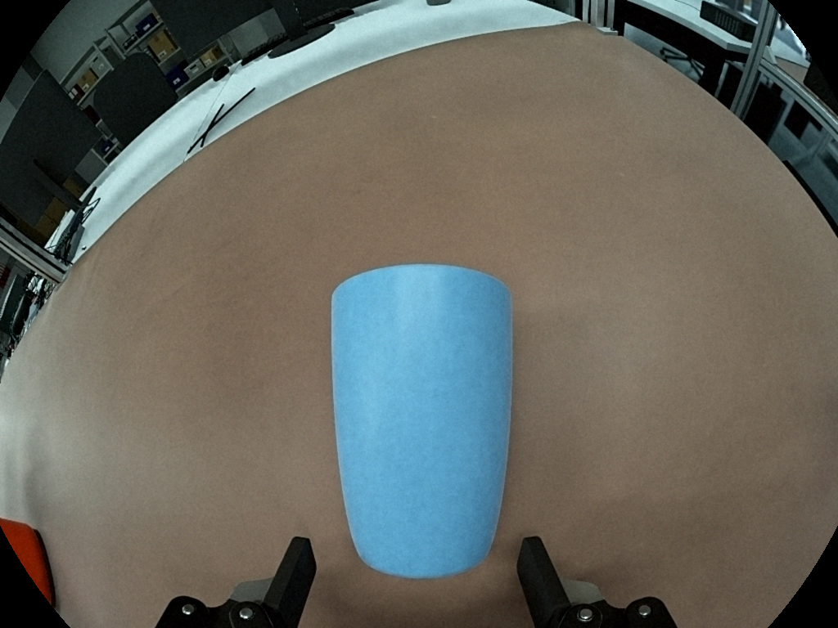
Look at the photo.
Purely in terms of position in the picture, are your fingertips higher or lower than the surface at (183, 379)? Lower
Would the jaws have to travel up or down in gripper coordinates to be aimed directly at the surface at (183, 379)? Up
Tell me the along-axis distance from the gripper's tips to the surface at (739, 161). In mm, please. Roughly 91 mm
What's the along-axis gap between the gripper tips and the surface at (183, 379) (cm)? Roughly 10.2 cm
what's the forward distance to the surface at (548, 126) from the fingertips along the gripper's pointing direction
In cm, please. Roughly 14.9 cm
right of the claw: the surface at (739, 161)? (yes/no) Yes
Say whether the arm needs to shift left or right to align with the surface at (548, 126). Right
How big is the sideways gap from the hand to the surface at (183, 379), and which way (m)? Left by 0.190 m
